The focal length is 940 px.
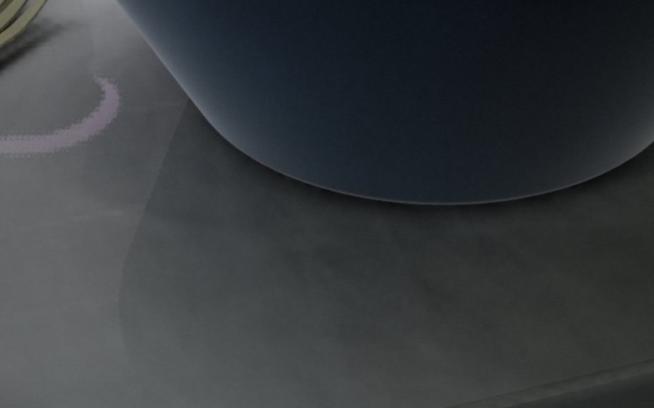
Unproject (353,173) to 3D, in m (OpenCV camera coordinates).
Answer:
(0.005, -0.006, 0.180)

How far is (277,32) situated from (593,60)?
0.050 metres

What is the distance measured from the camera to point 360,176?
18.0 centimetres

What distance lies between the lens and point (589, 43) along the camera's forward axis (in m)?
0.143

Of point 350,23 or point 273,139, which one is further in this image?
point 273,139

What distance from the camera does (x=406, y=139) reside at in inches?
6.50

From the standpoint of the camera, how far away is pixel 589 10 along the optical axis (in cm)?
13.5

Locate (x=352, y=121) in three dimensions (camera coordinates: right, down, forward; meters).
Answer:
(0.004, -0.014, 0.163)

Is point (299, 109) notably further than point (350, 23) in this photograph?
Yes

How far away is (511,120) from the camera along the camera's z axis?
0.159 m

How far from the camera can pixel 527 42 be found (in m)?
0.140

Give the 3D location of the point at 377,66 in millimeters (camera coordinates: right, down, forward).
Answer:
(8, -22, 147)

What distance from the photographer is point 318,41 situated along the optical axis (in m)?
0.145

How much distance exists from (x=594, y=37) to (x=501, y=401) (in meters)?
0.059

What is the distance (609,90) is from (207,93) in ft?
0.245

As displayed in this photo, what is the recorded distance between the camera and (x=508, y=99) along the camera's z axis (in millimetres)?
153

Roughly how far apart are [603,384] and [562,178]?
1.78 inches

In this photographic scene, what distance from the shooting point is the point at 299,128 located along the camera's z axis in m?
0.172
